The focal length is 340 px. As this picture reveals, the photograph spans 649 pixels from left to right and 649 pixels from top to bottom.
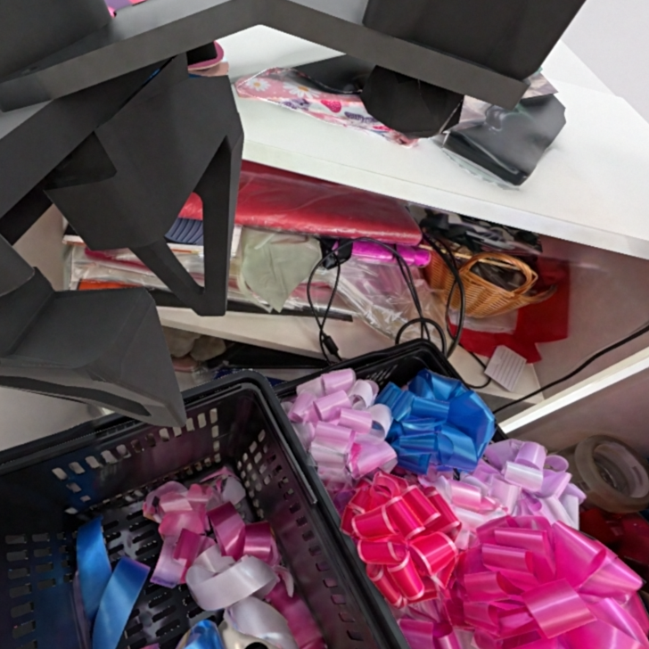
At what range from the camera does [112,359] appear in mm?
55

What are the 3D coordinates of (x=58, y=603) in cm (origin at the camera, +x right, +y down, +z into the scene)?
(-26.9, 28.2, 26.9)

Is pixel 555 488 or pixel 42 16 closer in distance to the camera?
pixel 42 16

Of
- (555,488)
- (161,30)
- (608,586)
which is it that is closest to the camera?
(161,30)

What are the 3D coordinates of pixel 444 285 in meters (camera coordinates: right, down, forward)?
(0.192, -0.055, 0.639)

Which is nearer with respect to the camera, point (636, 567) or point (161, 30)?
point (161, 30)

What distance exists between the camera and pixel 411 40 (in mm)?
54

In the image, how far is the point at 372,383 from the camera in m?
0.395

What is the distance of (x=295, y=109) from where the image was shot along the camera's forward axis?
0.369m

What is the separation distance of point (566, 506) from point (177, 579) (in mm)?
442

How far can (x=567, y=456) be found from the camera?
572mm

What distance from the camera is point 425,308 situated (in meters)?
0.603

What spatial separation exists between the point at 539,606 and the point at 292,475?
207mm

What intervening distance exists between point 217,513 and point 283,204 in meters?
0.429

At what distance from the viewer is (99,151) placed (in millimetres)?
60

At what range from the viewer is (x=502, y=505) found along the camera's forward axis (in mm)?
385

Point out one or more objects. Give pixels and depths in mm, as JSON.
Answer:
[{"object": "blue bow", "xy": [452, 431], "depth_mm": 392}, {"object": "large hot pink bow", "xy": [540, 631], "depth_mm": 261}, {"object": "loose pink ribbon curls", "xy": [187, 529], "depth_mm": 360}]

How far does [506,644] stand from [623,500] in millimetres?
369
